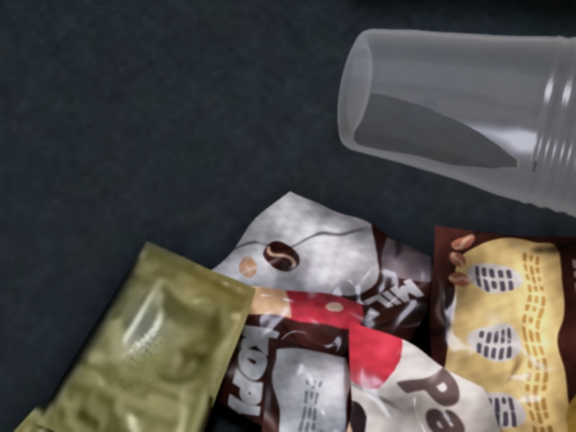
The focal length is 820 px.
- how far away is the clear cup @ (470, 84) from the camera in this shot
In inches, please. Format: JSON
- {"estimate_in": 9.7}
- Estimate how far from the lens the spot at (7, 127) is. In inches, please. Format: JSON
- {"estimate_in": 11.9}
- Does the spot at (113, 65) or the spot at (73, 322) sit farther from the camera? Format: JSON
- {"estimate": "spot at (113, 65)"}
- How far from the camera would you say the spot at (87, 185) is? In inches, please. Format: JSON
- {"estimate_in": 11.5}
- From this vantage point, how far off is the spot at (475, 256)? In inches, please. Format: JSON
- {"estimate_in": 9.7}
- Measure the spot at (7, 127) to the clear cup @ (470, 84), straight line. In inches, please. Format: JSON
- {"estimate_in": 6.7}
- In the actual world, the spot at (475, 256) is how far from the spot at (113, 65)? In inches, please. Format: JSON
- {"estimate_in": 6.2}
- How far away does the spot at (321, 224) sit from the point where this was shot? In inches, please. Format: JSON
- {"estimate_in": 10.4}
